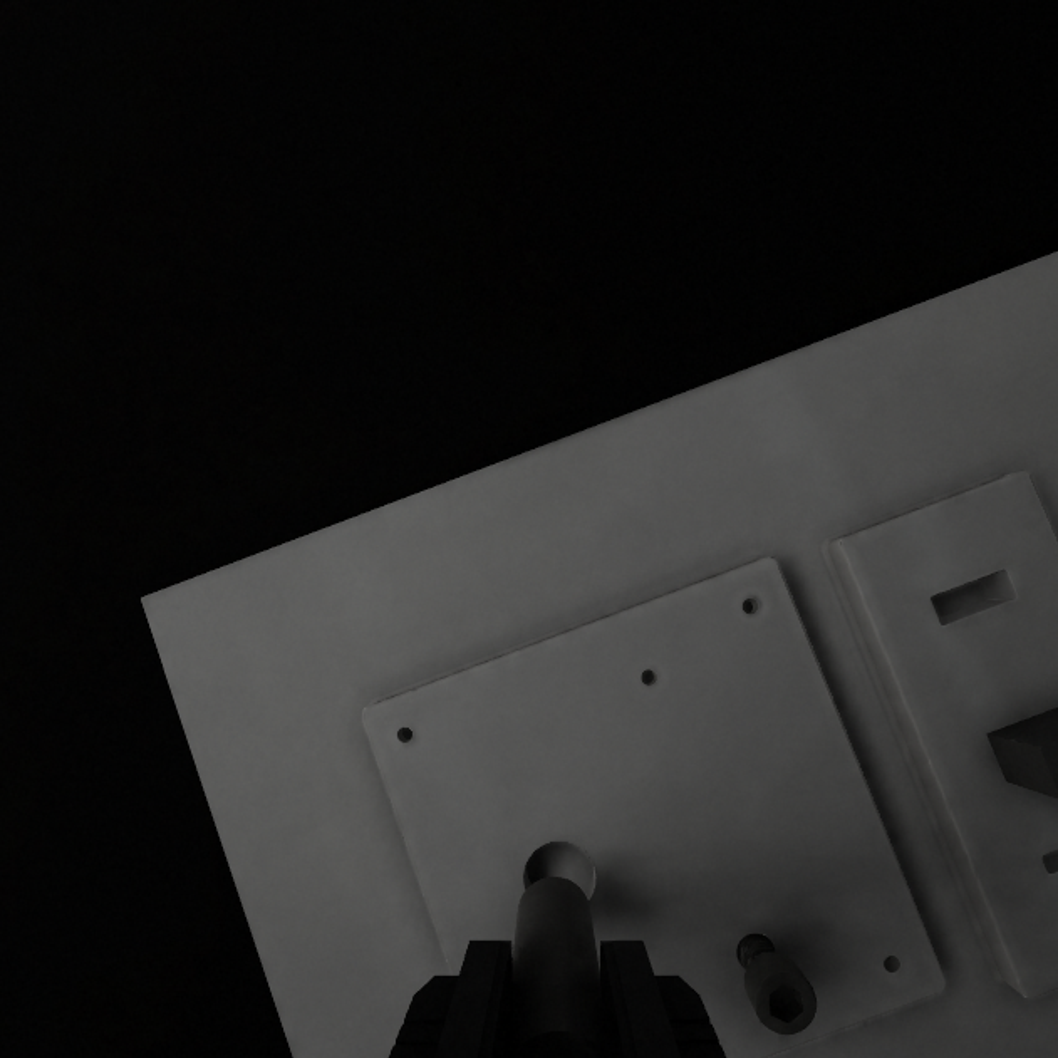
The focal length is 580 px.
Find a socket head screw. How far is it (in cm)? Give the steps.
Location: (783, 1008)
Endpoints: (748, 996), (801, 969)
Apparent span = sqrt((801 - 748)^2 + (996 - 969)^2) = 59 px
True span: about 1.3 cm
Depth = focal length * true span / apparent span = 580 * 1.3 / 59 = 12.8 cm
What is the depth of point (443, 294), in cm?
16.4
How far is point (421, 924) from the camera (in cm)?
14.9
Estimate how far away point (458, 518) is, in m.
0.154
